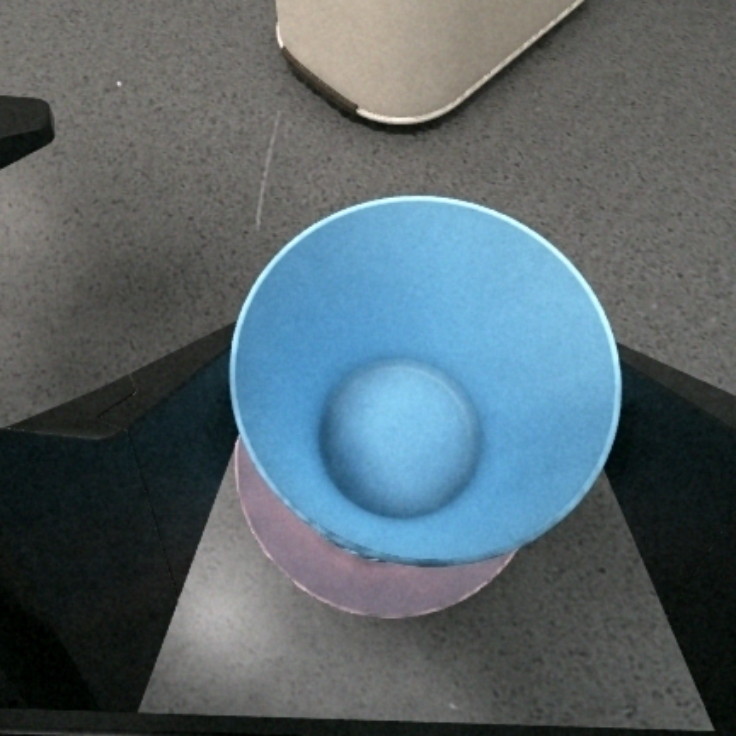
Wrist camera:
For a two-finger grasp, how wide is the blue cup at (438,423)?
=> Roughly 76 mm.
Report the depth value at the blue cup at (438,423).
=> I'd estimate 167 mm.
